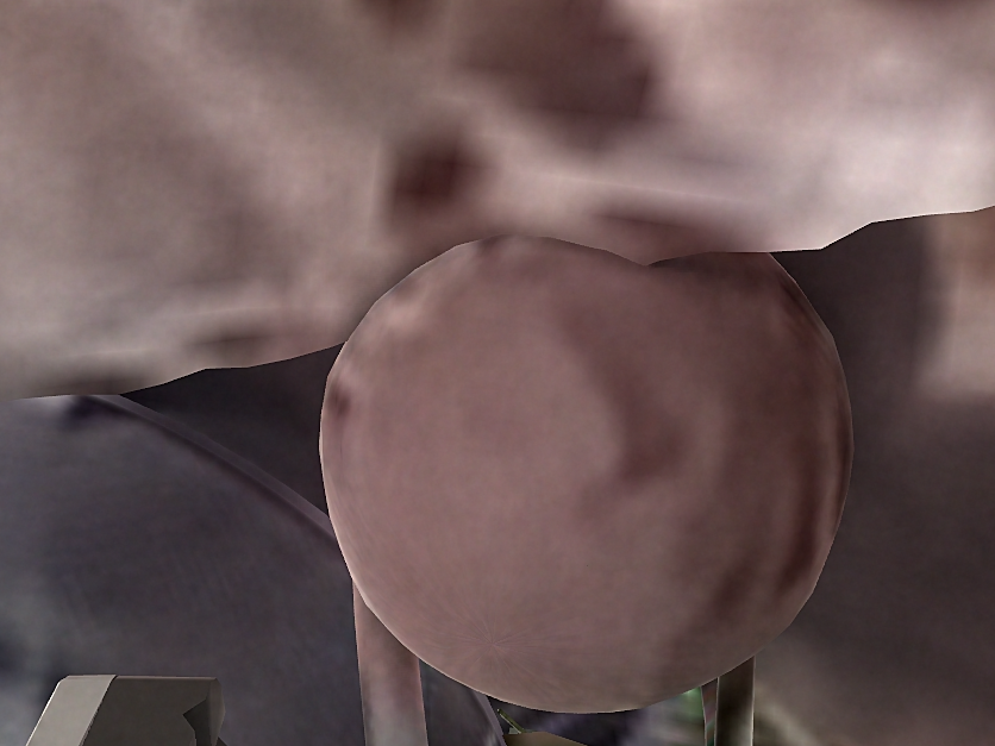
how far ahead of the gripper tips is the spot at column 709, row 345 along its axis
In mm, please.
29 millimeters in the pointing direction.
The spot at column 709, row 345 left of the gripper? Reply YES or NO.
NO
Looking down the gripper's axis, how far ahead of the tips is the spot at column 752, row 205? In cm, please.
Something like 2.8 centimeters.
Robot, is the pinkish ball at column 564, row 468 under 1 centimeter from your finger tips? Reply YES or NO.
NO
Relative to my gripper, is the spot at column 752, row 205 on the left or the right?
Right, as far as I can tell.
